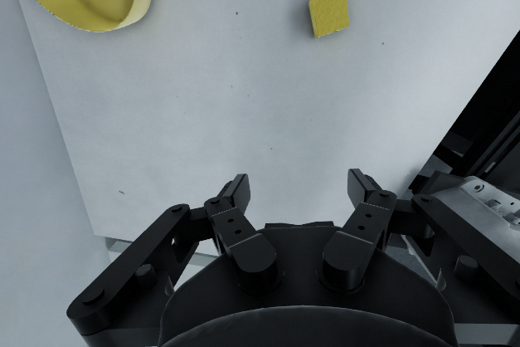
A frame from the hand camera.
Checking: how far is pixel (285, 205) from my camera right now in cm? Number only.
=> 38.7
Robot, is pixel (226, 165) under 14 centimeters from your finger tips? Yes or no?
=> No
The gripper tips — how far from pixel (279, 16) in cm? Number only.
=> 21.0
Side offset from my fingertips to pixel (285, 205) in cm?
=> left 1.9
